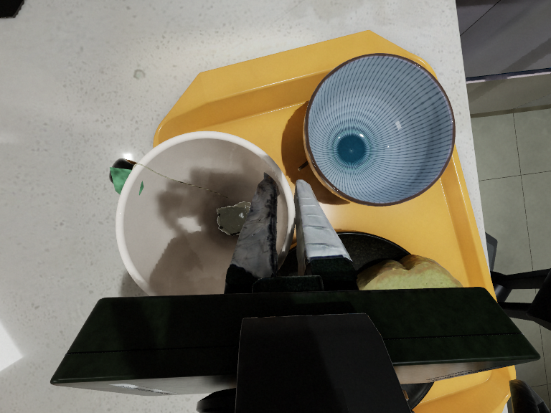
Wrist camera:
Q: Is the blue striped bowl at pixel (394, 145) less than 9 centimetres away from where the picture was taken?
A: no
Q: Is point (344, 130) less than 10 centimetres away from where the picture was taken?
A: no
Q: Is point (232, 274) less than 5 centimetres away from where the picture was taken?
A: no
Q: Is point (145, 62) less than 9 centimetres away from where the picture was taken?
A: no
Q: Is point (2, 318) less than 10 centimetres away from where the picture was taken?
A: no
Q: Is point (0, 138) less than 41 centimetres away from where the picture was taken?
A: yes
